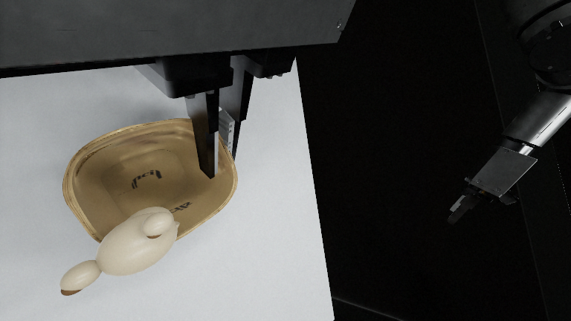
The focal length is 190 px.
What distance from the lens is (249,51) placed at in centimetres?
7.8

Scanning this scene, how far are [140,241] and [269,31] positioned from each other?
0.303ft

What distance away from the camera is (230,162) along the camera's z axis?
12.5cm

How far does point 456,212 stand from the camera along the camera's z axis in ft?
1.20

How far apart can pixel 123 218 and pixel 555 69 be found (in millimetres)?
520

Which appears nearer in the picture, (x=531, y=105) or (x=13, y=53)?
(x=13, y=53)

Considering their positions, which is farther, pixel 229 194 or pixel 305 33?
pixel 229 194

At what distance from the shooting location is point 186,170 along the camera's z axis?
16.6cm

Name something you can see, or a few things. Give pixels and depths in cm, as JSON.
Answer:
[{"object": "brown bag-shaped holder", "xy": [111, 191], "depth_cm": 13.3}]

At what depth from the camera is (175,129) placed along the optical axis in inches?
4.72

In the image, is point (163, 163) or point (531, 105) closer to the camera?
point (163, 163)

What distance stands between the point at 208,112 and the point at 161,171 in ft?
0.34

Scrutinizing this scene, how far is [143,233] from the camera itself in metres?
0.07

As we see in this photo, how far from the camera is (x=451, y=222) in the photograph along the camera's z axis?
14.65 inches

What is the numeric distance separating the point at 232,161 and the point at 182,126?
3.7 cm

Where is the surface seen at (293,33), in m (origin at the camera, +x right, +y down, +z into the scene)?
(0.003, -0.055, 0.080)

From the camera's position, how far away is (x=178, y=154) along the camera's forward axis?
16.3 cm

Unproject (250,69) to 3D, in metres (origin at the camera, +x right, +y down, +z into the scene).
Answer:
(-0.016, -0.042, 0.085)
